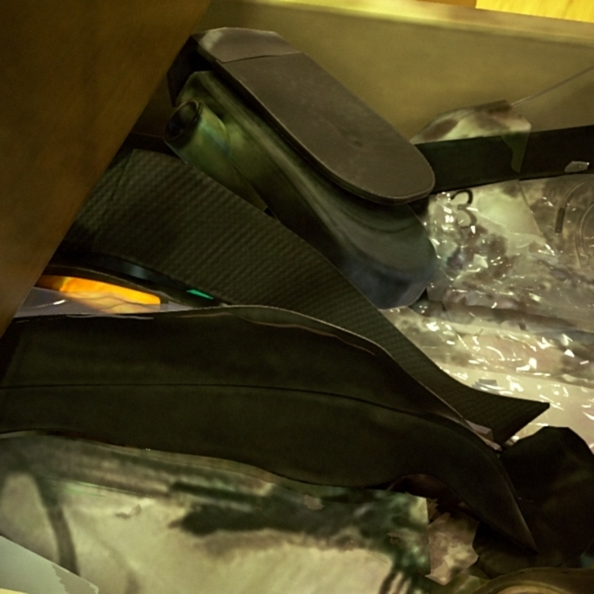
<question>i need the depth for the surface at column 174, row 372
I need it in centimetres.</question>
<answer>~46.5 centimeters</answer>
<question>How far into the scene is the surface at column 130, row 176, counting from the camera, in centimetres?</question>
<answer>~54.1 centimeters</answer>
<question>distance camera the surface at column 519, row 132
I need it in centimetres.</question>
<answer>~61.3 centimeters</answer>
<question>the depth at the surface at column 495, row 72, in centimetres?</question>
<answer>~63.3 centimeters</answer>
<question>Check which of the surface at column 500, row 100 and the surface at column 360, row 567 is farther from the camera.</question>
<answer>the surface at column 500, row 100</answer>
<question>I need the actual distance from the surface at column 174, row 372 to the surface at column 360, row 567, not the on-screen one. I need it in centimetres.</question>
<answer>~6.0 centimeters</answer>
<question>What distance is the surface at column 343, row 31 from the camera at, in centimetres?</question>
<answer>~63.9 centimeters</answer>
